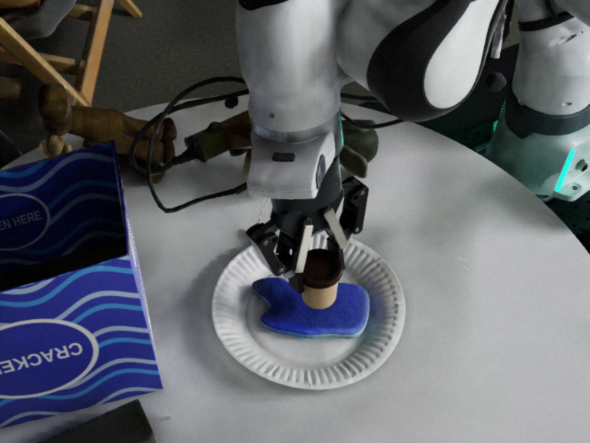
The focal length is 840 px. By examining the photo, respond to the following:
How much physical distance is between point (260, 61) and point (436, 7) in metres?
0.15

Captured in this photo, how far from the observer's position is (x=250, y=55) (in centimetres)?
72.7

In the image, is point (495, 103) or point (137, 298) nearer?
point (137, 298)

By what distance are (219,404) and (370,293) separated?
226 mm

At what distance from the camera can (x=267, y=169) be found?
75.9cm

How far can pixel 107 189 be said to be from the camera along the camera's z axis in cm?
90.1

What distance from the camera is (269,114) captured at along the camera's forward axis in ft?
2.50

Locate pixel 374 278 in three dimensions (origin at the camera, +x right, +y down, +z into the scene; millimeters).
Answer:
(96, 68, 1011)

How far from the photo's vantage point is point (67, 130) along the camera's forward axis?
1045mm

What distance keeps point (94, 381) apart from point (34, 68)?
182.0 centimetres

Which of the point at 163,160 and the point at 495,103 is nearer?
the point at 163,160

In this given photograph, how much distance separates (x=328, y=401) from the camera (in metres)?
0.92

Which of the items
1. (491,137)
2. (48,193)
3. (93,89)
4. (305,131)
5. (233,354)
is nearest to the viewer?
(305,131)

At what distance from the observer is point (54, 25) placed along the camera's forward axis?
260.4cm

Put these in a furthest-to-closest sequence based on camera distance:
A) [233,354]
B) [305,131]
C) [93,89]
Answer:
[93,89]
[233,354]
[305,131]

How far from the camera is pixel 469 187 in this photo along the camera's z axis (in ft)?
3.70

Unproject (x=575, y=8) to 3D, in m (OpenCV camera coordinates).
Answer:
(0.336, -0.254, 1.004)

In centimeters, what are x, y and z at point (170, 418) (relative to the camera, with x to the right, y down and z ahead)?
(-13.4, 21.2, 90.5)

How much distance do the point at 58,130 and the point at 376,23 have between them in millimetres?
488

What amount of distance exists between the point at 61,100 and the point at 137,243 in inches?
7.89

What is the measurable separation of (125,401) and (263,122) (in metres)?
0.36

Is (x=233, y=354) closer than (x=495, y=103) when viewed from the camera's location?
Yes

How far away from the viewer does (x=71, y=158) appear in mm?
855
